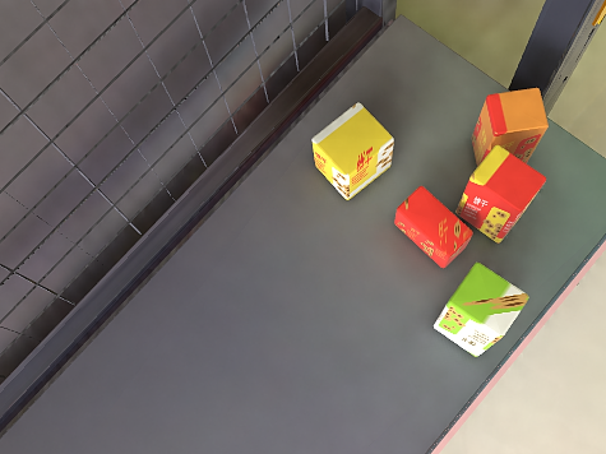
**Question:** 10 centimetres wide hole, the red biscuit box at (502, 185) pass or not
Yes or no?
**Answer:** Yes

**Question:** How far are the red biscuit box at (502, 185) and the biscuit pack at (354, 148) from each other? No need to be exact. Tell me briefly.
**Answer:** approx 15 centimetres

